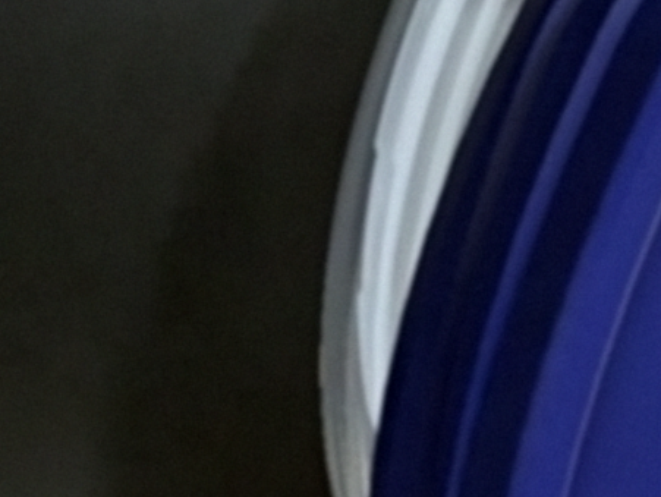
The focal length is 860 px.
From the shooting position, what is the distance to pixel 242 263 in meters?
0.212

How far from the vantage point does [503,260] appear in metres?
0.096

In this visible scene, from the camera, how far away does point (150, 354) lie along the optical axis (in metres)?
0.213

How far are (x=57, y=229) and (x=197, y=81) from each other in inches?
1.73

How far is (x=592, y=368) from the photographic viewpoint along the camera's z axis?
3.56 inches

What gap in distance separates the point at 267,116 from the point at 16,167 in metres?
0.053

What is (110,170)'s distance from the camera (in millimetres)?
197

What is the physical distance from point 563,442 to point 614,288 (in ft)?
0.061

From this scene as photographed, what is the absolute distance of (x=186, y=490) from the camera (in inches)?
8.95

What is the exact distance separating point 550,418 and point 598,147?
0.097 ft

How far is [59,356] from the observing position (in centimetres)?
20.7

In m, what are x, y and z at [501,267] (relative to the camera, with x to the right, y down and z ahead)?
(0.020, 0.002, 0.096)

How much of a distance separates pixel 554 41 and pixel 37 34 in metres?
0.120

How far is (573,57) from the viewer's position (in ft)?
0.314

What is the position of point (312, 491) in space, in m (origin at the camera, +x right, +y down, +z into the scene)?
(-0.005, 0.069, 0.239)

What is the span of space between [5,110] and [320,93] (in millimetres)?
65

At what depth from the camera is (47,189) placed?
19.5 centimetres

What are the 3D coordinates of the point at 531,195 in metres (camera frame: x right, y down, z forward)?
(0.022, -0.006, 0.094)
